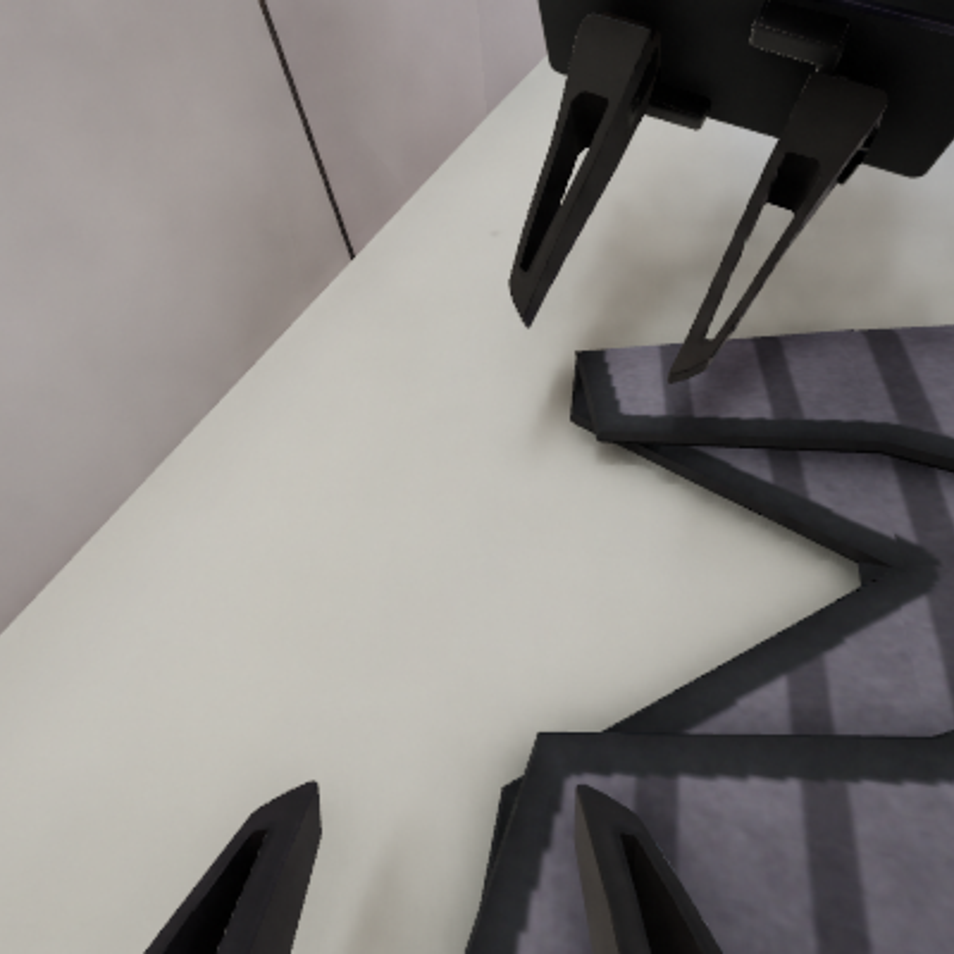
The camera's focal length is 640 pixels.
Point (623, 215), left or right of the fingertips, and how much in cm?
Right by 6.4 cm.
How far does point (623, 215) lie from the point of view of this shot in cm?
~26.8 cm.
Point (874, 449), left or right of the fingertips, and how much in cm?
Right by 9.6 cm.
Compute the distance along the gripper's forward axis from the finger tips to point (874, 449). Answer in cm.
~6.9 cm.
